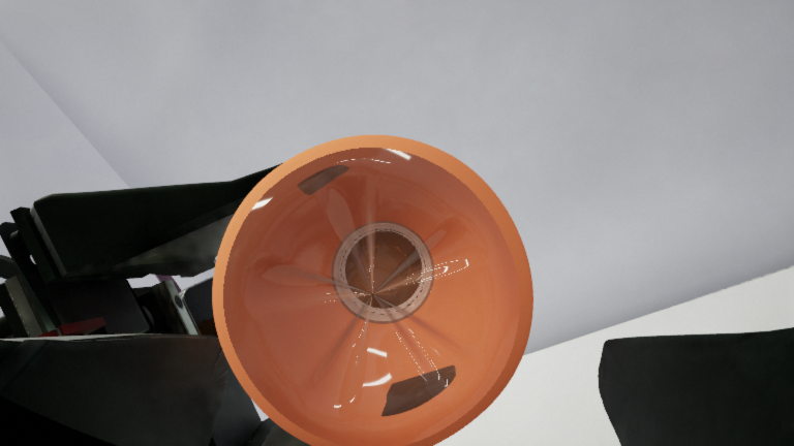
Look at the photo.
[request] Work out how far the gripper fingertips are from the point at [8, 320].
[reply] 4.2 in
[request] left or right to line up w/ the point at [701, 21]?
[reply] right
[request] Along the approach direction, how far must the gripper still advance to reach the point at [509, 17]?
[reply] 16.8 in
[request] Is the point at [509, 17] to your left, gripper-wise?
[reply] no
[request] camera to the point at [701, 21] distance pls
[reply] 17.0 in
